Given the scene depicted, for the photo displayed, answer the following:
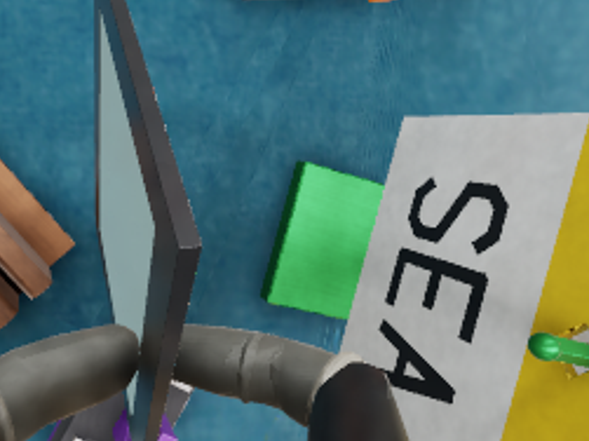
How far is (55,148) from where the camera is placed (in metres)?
0.268

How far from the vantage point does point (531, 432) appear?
184 millimetres

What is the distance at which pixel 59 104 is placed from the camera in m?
0.265

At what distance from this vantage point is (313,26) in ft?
1.080

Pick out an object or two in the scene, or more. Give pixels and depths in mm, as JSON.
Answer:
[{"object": "dark framed translucent panel", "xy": [167, 226], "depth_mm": 92}]

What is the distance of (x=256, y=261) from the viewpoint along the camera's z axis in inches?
13.26

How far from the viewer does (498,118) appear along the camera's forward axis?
8.45 inches

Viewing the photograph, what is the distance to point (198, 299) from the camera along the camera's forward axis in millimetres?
323
